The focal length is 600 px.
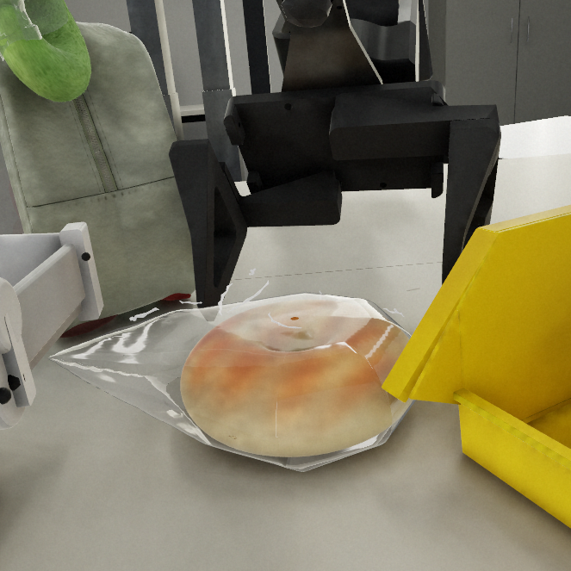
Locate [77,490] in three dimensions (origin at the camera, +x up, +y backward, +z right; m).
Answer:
(-0.071, -0.208, -0.072)

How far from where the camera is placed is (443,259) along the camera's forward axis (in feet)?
0.769

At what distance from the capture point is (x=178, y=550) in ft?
0.579

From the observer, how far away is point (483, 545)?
167mm

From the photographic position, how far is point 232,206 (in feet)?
0.986

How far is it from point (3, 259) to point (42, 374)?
87 mm

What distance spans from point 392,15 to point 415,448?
22.0 cm

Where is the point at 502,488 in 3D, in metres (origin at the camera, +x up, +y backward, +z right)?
(-0.065, -0.189, 0.070)

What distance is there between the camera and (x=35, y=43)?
24.9 centimetres

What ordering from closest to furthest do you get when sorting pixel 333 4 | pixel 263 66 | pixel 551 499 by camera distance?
pixel 551 499
pixel 333 4
pixel 263 66

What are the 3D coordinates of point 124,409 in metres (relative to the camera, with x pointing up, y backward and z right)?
(-0.054, -0.257, -0.069)

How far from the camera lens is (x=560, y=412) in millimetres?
223

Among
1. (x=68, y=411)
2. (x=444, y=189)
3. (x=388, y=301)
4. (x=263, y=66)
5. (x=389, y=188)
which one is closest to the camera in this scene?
(x=68, y=411)

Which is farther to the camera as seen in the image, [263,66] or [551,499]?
[263,66]

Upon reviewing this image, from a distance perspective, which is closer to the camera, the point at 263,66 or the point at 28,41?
the point at 28,41

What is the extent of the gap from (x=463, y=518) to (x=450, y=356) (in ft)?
0.163

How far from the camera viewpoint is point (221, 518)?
18.8 cm

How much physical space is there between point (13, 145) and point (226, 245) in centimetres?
10.9

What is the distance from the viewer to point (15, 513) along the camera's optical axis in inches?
7.83

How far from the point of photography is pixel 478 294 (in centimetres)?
19.2

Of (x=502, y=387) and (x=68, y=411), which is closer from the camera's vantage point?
(x=502, y=387)

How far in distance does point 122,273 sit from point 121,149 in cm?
6.6

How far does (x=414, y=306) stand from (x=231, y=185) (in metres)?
0.124
